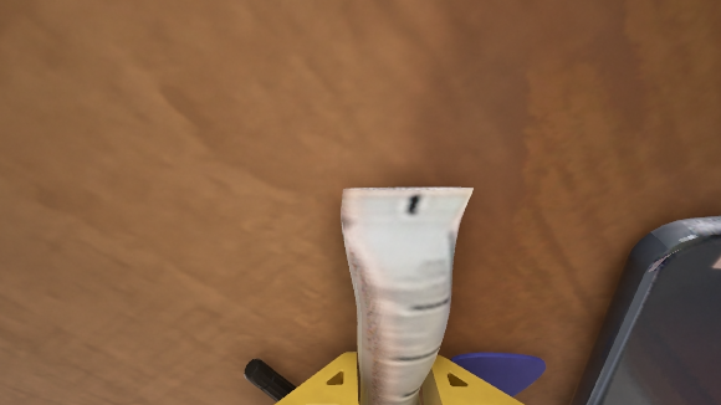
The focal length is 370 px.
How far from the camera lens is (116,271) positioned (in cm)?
9.6

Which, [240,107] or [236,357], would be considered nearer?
[240,107]

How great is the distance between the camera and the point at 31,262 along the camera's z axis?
9.3 cm

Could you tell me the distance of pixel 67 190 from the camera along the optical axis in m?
0.08

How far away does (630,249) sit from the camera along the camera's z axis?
9.6 cm

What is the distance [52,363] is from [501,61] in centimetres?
15.7

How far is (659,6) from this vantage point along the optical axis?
0.07m

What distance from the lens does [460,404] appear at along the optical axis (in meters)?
0.09

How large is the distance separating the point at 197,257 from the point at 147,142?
3.2 centimetres

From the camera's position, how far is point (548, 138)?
7.9 centimetres

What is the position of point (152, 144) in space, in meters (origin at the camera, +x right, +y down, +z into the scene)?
(-0.044, -0.012, 0.077)

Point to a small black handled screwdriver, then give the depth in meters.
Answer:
(271, 379), 0.115 meters

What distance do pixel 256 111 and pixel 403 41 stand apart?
3.1cm

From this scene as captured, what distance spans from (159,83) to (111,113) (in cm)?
1.3

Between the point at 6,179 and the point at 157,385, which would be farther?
the point at 157,385

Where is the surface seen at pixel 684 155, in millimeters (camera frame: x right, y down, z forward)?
(70, -10, 82)

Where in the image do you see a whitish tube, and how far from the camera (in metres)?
[417, 302], 0.086 metres

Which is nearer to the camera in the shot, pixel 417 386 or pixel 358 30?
pixel 358 30

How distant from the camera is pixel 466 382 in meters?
0.10
